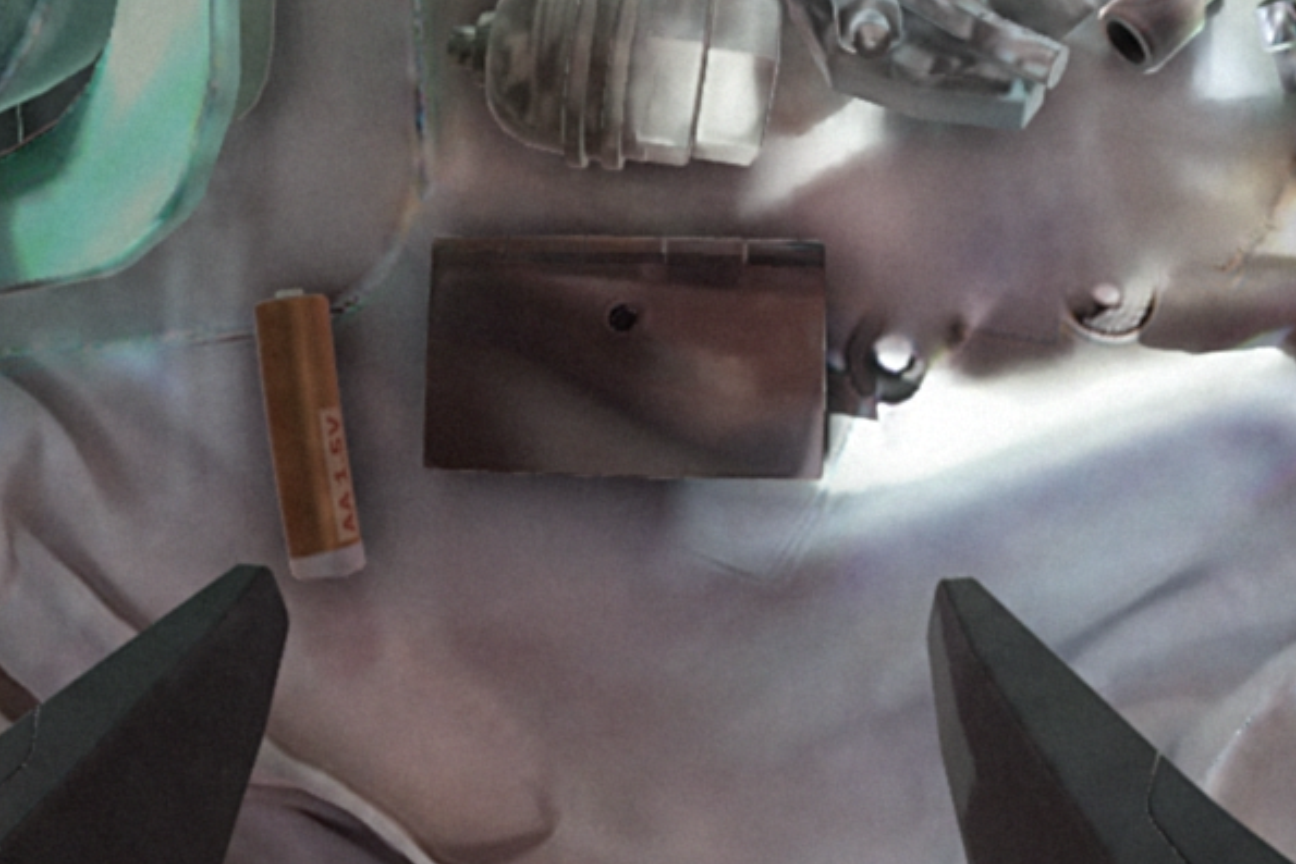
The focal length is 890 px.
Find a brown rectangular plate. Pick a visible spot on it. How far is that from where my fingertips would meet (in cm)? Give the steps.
Where the fingertips would meet: pixel (592, 613), depth ≈ 9.9 cm
Brown rectangular plate: pixel (536, 408), depth ≈ 14.4 cm
Forward = object depth − fingertip depth = 14.4 − 9.9 = 4.5 cm
Right of the fingertips ≈ -1.5 cm
Down from the fingertips ≈ -2.2 cm
Distance = √(forward² + right² + down²) = √(4.5² + (-1.5)² + (-2.2)²) = 5.2 cm
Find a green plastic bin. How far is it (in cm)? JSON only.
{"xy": [57, 210], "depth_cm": 8.6}
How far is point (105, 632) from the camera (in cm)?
13.9
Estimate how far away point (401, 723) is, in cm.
14.9
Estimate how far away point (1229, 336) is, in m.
0.14
